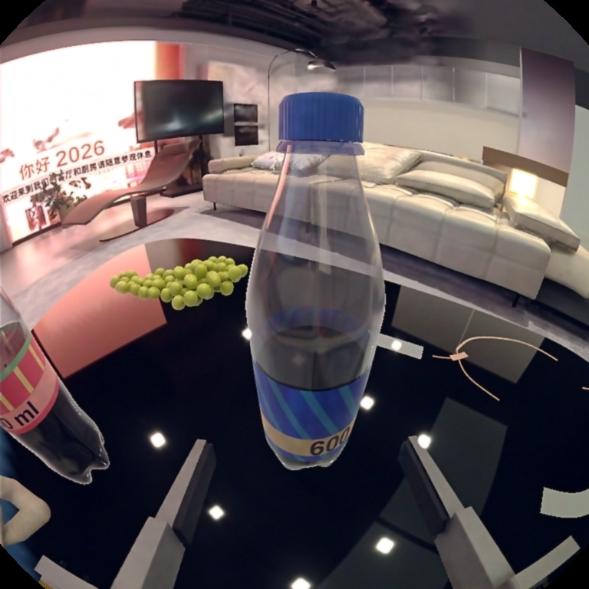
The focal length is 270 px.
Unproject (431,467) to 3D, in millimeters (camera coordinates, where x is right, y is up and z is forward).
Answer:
(53, -67, 78)

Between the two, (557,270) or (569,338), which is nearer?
(569,338)

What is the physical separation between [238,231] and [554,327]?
204.1cm

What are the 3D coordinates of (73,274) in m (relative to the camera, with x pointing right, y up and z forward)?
(-1.460, 0.129, 1.326)

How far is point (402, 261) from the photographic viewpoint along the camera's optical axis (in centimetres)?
142.2

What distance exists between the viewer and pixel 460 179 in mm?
1439

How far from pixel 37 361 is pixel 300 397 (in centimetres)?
16.3

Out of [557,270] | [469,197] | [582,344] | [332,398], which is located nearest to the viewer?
[332,398]

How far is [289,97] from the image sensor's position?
6.9 cm

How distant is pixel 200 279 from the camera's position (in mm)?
391

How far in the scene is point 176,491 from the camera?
6.9 cm

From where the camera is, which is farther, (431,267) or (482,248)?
(431,267)

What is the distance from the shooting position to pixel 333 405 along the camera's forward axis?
4.53 inches

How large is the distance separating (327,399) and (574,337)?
1534 millimetres

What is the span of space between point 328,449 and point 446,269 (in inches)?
58.73

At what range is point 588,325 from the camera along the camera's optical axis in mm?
691

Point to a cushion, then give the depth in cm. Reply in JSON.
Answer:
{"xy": [523, 212], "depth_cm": 93.8}

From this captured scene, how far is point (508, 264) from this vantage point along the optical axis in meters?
0.939

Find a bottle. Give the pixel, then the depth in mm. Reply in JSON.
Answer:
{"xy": [301, 291], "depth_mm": 88}
